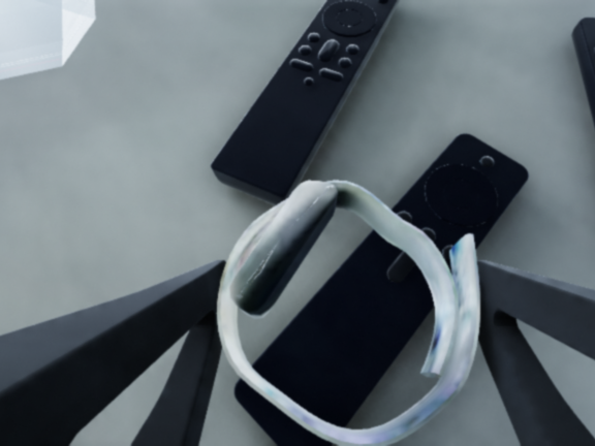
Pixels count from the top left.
- the wristband at pixel (257, 278) depth from viewpoint (m): 0.09
- Distance (pixel (386, 425), pixel (318, 295)) (m): 0.05
- d(the wristband at pixel (257, 278), pixel (345, 183)) (m): 0.04
- pixel (482, 292) z distance from camera (m): 0.08
- pixel (409, 289)-pixel (378, 221) closer to camera: pixel (378, 221)
